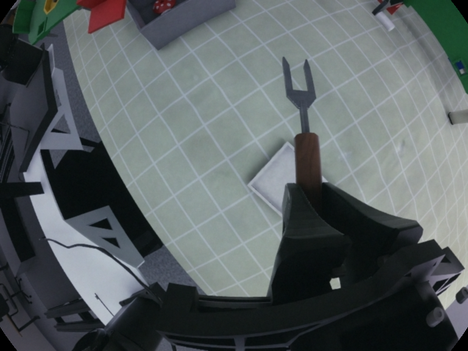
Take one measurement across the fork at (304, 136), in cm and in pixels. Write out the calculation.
Physical size ~ 1.7 cm
Endpoints: (293, 138), (318, 135)
Size in pixels = sqrt((318 - 293)**2 + (138 - 135)**2) = 25 px
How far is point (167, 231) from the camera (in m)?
0.230
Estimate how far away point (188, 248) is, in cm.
22.9
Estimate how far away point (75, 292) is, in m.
0.331
